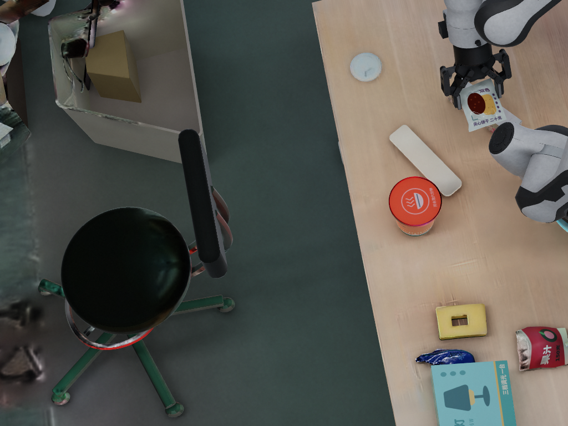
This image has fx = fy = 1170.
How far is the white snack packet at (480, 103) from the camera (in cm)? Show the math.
True size: about 9.5 cm
Edge pixels: (473, 84), (488, 125)
Size in the image = sqrt((488 - 473)^2 + (125 - 84)^2) = 44 px
Distance = focal length * true size / size in the image = 1170 * 9.5 / 44 = 252.6 cm
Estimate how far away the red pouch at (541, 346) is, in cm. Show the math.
True size: about 8.7 cm
Edge pixels: (540, 326), (544, 367)
Size in the image = sqrt((544 - 540)^2 + (367 - 326)^2) = 41 px
Distance = focal length * true size / size in the image = 1170 * 8.7 / 41 = 248.3 cm
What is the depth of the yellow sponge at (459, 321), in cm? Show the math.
True size: about 10.0 cm
Edge pixels: (437, 323), (485, 319)
Size in the image = sqrt((485 - 437)^2 + (323 - 319)^2) = 48 px
Distance = focal length * true size / size in the image = 1170 * 10.0 / 48 = 243.8 cm
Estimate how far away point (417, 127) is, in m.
2.621
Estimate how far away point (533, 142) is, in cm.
221.9
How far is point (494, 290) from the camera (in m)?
2.474
